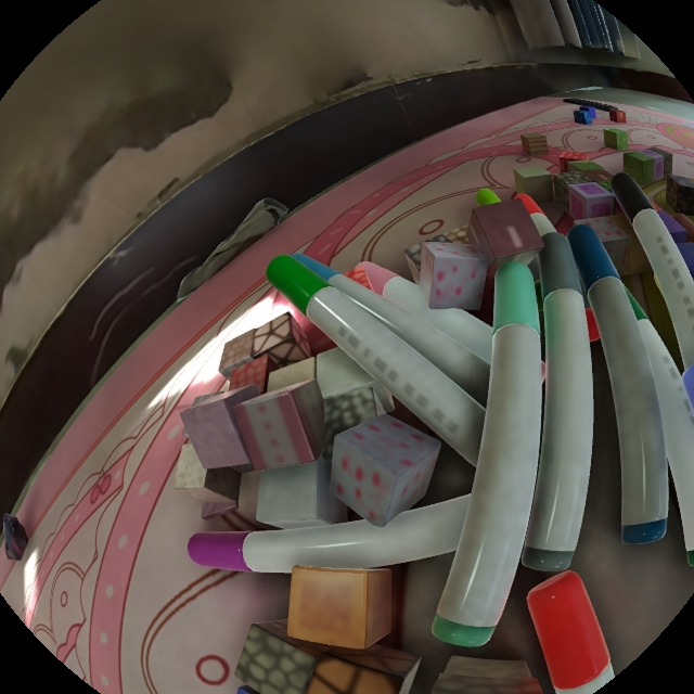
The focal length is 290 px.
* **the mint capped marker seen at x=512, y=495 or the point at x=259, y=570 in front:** mint capped marker seen at x=512, y=495
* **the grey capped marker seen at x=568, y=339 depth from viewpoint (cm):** 6.2
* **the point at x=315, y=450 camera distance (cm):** 7.2
